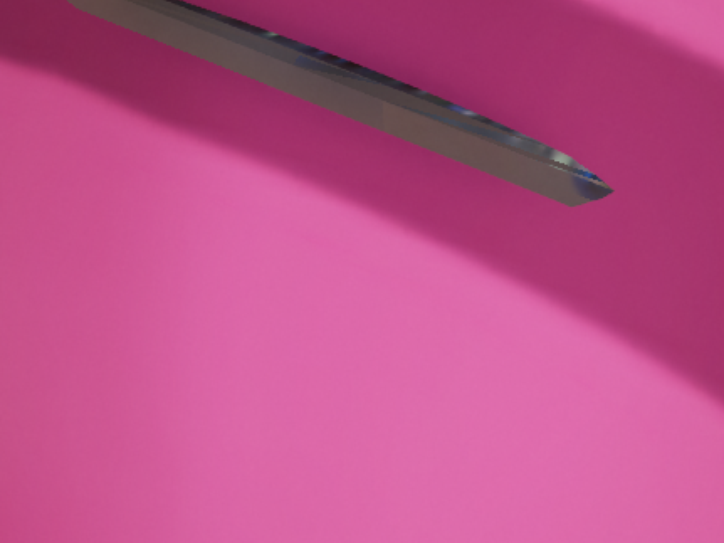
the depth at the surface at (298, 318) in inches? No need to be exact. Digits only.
11

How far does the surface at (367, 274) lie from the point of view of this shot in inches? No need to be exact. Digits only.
11

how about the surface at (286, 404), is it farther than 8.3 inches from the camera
yes

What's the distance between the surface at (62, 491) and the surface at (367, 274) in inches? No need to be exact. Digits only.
3

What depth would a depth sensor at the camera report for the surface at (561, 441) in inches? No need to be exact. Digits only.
10

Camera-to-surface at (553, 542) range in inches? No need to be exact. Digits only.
10

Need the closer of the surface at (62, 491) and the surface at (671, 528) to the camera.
surface at (671, 528)

